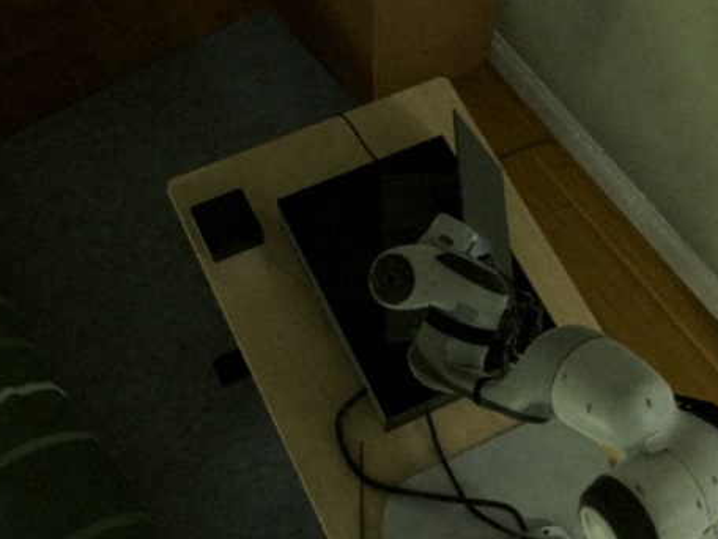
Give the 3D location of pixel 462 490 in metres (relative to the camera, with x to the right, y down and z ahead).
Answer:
(0.181, 0.387, 1.753)

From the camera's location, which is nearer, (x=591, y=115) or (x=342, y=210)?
(x=342, y=210)

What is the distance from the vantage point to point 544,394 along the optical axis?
3.759 feet

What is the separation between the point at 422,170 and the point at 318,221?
22.7 cm

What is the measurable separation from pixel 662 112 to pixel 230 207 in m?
1.276

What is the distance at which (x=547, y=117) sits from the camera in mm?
3167

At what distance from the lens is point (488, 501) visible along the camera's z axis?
1.700 metres

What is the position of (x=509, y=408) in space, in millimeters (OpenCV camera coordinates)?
(182, 168, 1212)

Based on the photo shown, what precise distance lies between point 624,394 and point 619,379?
20 millimetres

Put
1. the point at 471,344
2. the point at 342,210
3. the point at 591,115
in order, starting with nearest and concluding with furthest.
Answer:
the point at 471,344, the point at 342,210, the point at 591,115

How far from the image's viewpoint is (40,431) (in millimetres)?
2382

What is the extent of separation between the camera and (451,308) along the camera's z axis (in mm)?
1323

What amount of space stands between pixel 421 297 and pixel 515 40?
198.9 centimetres

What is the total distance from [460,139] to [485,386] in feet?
1.996

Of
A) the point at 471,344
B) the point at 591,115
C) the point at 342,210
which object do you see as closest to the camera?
the point at 471,344

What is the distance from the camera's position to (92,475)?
237.6 centimetres

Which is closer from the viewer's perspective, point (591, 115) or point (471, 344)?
point (471, 344)

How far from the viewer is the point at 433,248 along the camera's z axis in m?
1.431

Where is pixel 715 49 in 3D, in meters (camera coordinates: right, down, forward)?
(0.825, -0.507, 2.343)

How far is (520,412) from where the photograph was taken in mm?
1202

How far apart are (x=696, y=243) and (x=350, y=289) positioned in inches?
54.00

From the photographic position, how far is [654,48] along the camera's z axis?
254.2 centimetres
